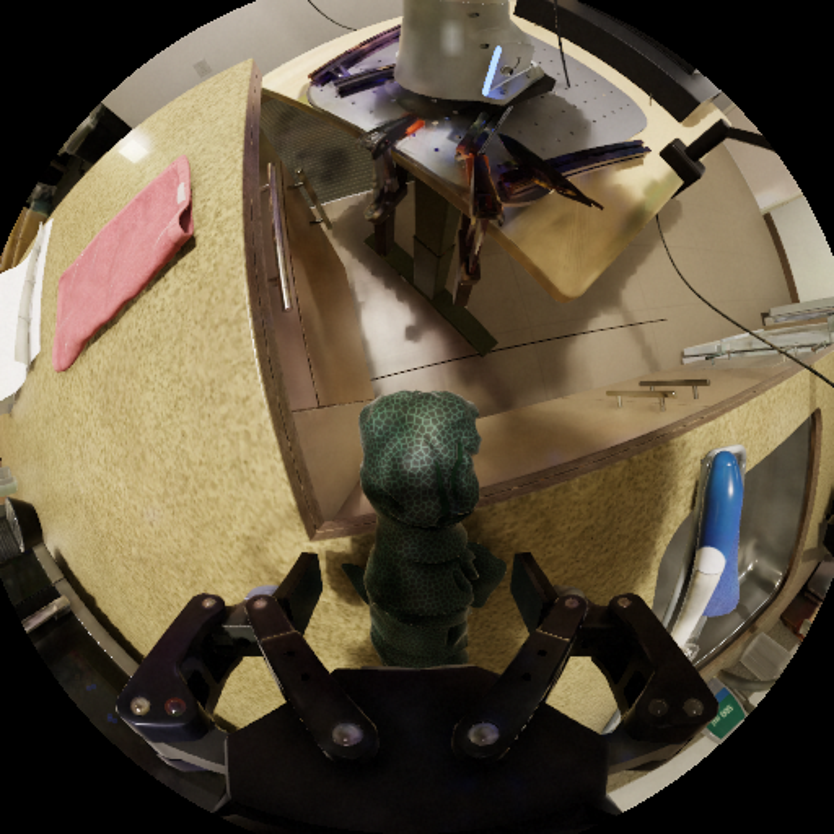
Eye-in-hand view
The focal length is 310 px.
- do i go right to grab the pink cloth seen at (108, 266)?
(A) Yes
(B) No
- (B)
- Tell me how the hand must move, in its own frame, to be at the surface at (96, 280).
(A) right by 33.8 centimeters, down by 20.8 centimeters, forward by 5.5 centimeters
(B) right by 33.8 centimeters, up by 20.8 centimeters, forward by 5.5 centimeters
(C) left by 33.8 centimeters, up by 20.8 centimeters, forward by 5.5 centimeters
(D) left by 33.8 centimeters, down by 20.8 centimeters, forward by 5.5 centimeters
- (C)
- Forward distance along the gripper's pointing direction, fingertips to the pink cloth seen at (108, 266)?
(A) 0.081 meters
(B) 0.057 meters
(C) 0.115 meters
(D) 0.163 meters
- (B)
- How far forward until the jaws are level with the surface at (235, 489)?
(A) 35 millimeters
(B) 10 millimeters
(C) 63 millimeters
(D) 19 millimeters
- (C)
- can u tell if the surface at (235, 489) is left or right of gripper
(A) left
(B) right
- (A)
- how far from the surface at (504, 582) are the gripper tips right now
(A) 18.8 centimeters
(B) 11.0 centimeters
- (B)
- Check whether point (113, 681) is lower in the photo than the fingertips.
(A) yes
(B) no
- (A)
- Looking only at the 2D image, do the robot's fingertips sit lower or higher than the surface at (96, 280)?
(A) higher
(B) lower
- (B)
